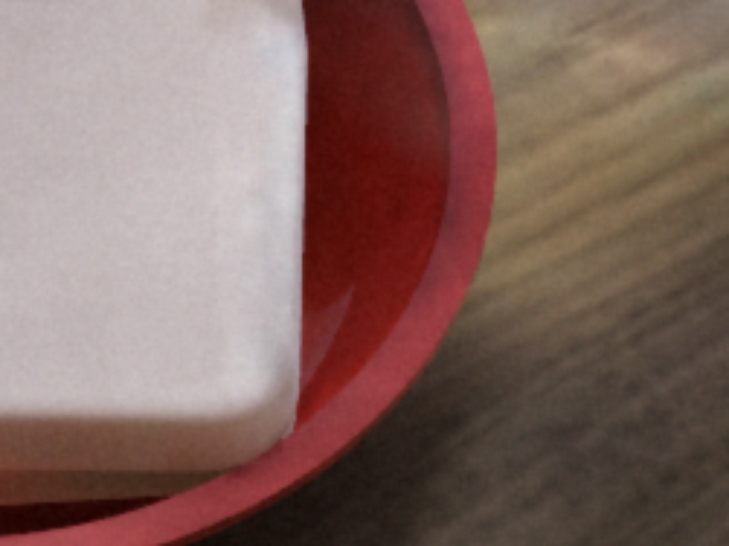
- pixel x=329, y=126 distance to camera: 116.8cm
- pixel x=18, y=471 distance to camera: 110.6cm
- pixel x=387, y=117 distance from lens: 115.6cm
